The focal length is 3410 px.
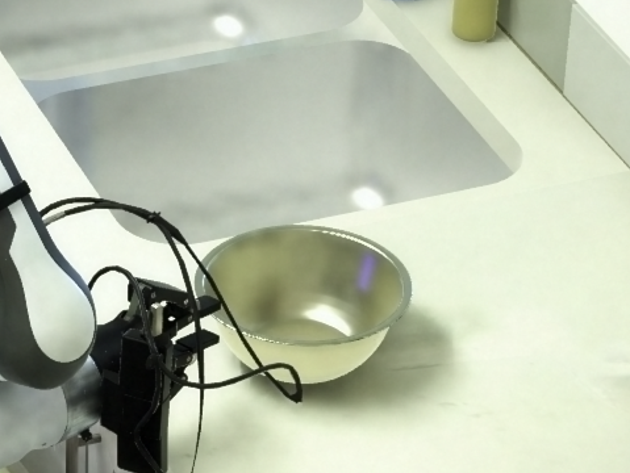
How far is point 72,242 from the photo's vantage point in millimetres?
3317

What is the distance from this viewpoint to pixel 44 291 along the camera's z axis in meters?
2.74

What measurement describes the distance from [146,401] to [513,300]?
20.69 inches

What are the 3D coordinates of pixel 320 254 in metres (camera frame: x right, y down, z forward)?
(0.005, 0.017, 3.217)

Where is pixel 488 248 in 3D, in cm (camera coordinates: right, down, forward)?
(17.0, 1.2, 334.0)

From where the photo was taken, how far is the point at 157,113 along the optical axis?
3689mm

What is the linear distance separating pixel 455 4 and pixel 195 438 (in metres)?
0.78

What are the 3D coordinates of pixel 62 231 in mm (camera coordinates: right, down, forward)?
(-247, -5, 3332)

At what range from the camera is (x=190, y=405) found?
3.10 meters

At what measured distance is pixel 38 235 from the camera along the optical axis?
274.6 centimetres

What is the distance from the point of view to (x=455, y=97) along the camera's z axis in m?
3.63

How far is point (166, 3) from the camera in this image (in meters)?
4.11

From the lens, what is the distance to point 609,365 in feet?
10.45

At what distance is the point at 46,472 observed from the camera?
136.67 inches
